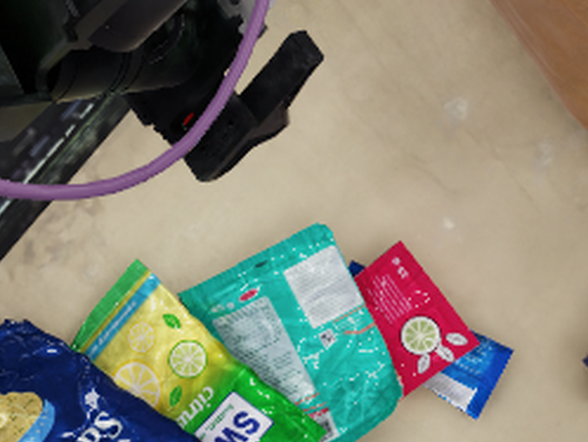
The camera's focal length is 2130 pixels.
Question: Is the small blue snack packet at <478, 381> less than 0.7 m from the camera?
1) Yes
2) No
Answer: 2) No

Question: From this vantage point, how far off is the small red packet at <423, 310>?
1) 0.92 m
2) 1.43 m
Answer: 2) 1.43 m

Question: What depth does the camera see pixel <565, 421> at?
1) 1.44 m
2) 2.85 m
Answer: 1) 1.44 m

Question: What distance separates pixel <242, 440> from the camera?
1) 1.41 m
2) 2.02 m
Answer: 1) 1.41 m

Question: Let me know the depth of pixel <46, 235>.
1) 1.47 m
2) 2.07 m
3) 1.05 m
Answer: 1) 1.47 m

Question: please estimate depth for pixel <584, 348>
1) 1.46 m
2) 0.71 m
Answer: 1) 1.46 m

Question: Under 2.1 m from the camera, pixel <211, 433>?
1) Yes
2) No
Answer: 1) Yes

